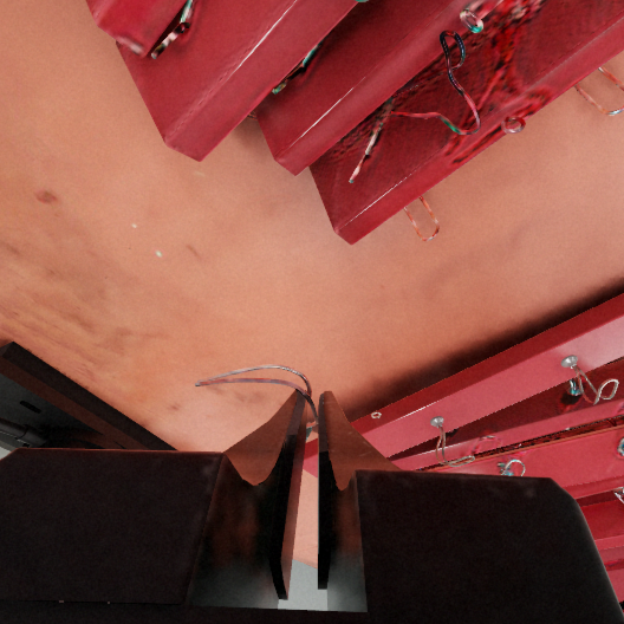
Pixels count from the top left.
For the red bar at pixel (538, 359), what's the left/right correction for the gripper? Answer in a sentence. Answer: Relative to the jaws, the side-to-side position of the red bar at pixel (538, 359) is 0.138 meters right.
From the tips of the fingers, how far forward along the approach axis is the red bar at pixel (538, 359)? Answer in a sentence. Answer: The along-axis distance from the fingertips to the red bar at pixel (538, 359) works out to 0.073 meters.
